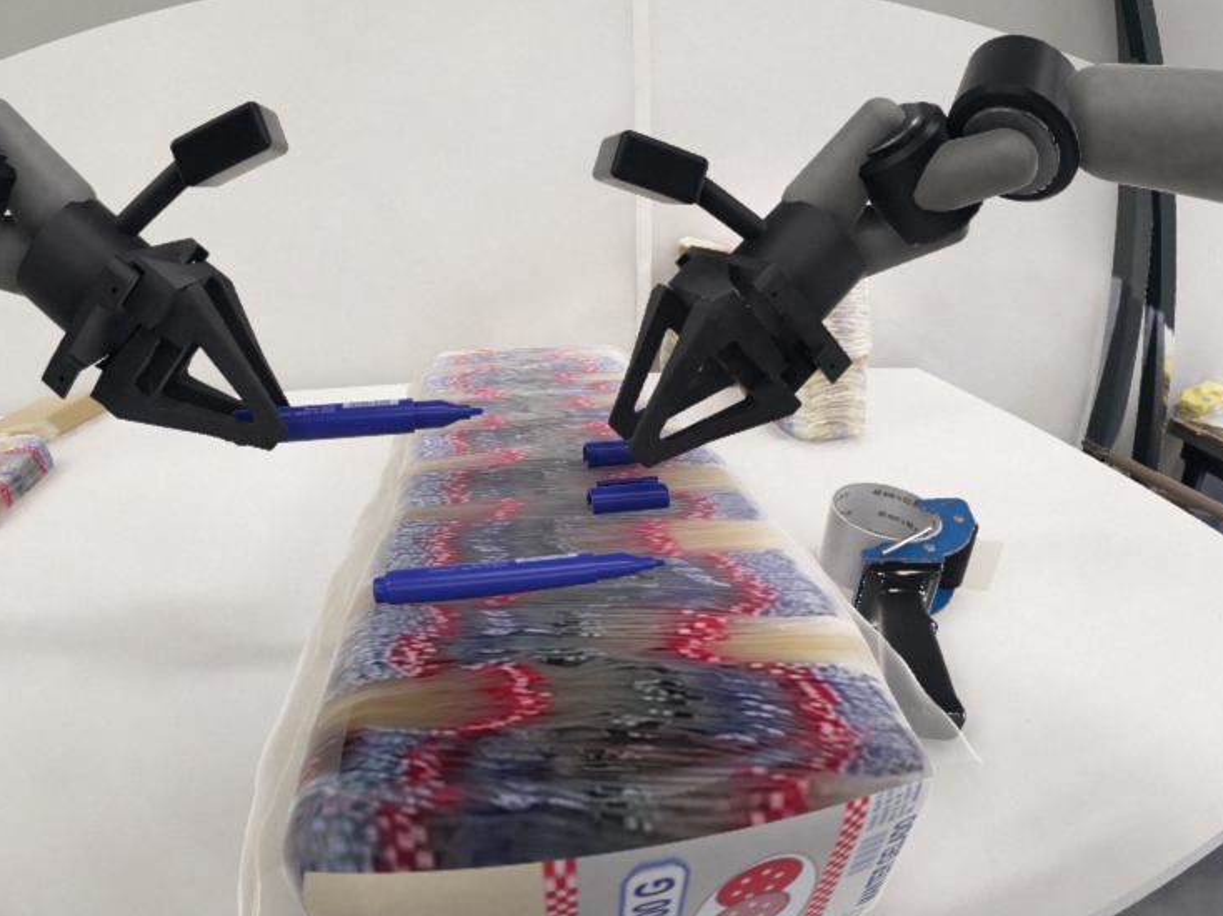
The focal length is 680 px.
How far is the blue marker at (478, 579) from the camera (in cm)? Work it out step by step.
True span: about 12.3 cm
Edge pixels: (373, 589), (664, 563)
Span in the image = sqrt((664 - 373)^2 + (589 - 563)^2) = 292 px
Depth = focal length * true span / span in the image = 680 * 12.3 / 292 = 28.6 cm
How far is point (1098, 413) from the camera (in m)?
1.105
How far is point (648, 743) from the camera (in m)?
0.196
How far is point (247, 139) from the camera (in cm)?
23.5
